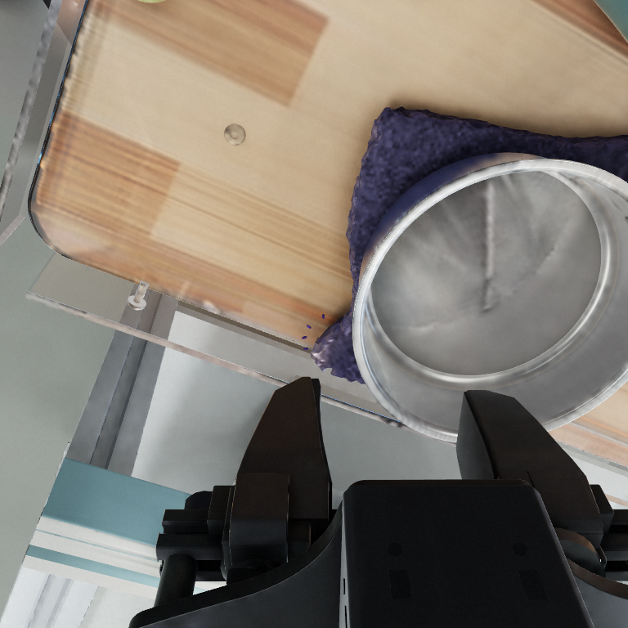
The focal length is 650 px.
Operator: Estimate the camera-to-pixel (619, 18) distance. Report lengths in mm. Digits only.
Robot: 183
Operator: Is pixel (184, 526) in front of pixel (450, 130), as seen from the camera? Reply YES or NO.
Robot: YES
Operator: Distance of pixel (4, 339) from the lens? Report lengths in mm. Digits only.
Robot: 854
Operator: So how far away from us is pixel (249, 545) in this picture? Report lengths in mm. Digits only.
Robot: 117
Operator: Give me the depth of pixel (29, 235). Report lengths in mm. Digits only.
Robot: 780
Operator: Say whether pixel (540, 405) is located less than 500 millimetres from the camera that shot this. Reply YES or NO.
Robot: YES
